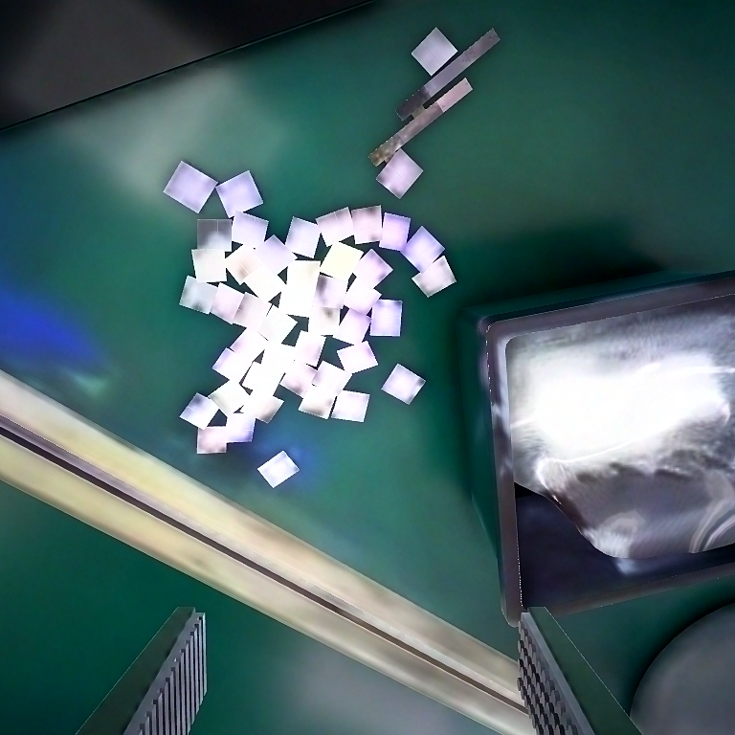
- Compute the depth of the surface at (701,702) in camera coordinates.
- 34.9 cm
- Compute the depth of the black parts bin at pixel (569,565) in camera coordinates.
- 27.4 cm
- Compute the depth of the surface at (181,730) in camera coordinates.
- 15.8 cm
